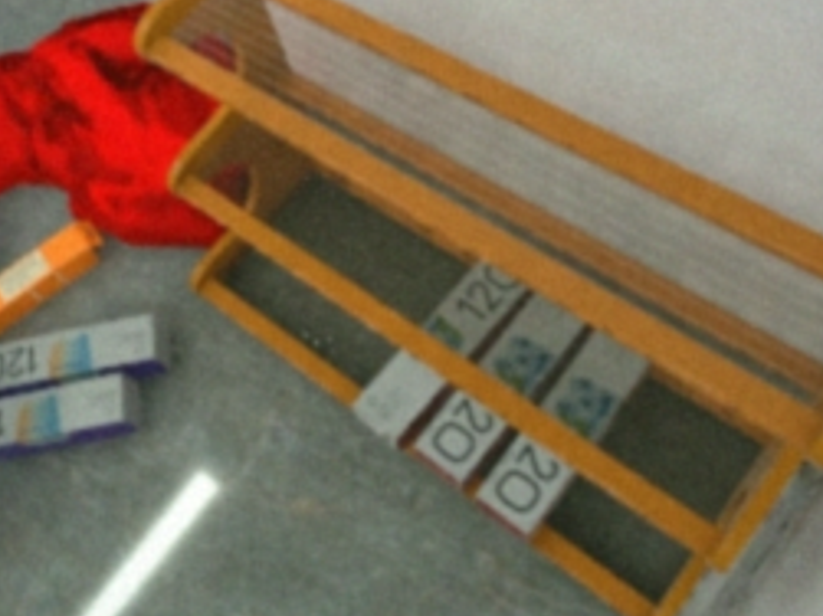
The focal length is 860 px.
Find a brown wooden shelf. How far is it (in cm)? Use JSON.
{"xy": [516, 227], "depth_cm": 48.2}
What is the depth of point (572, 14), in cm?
53.3
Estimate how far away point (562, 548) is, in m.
0.649
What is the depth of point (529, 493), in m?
0.634
